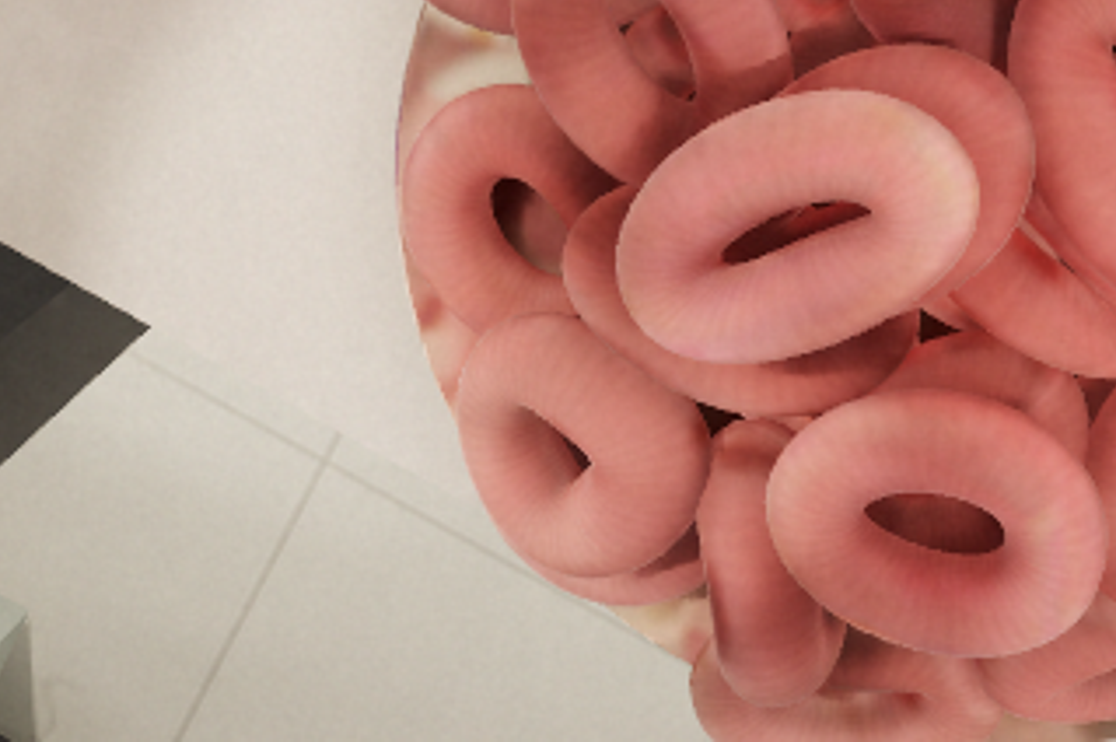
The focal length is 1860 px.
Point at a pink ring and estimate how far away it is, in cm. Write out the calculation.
Pixel: (809, 498)
Opposite edges: (777, 465), (1101, 573)
Span in pixels = √((1101 − 777)² + (573 − 465)²) = 342 px
Real span ≈ 2.6 cm
Depth = focal length × real span / span in pixels = 1860 × 2.6 / 342 = 14.1 cm
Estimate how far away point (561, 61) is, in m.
0.138
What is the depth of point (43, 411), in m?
0.319
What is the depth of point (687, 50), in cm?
14.5
